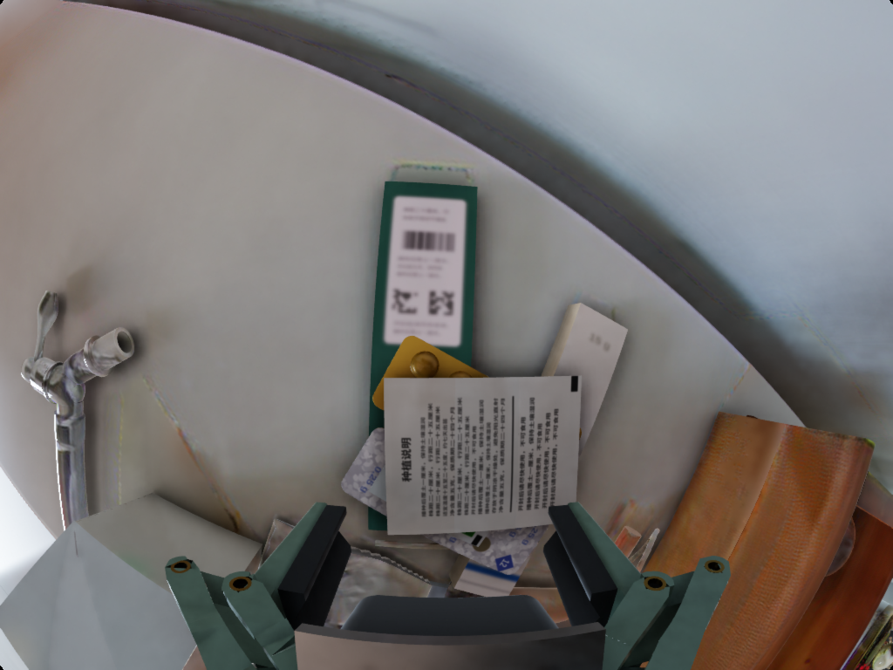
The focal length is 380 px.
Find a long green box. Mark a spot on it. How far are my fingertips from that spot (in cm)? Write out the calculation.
Where the fingertips would meet: pixel (447, 516), depth ~ 14.1 cm
Long green box: pixel (435, 307), depth ~ 18.6 cm
Ahead = object depth - fingertip depth = 18.6 - 14.1 = 4.5 cm
Right of the fingertips ~ -0.6 cm
Down from the fingertips ~ -8.6 cm
Total distance = sqrt(ahead**2 + right**2 + down**2) = sqrt(4.5**2 + (-0.6)**2 + (-8.6)**2) = 9.7 cm
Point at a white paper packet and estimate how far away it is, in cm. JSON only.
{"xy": [527, 470], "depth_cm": 17.8}
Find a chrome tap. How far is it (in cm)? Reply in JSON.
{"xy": [53, 387], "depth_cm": 14.8}
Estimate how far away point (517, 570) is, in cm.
17.8
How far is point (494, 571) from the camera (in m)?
0.18
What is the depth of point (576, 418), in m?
0.18
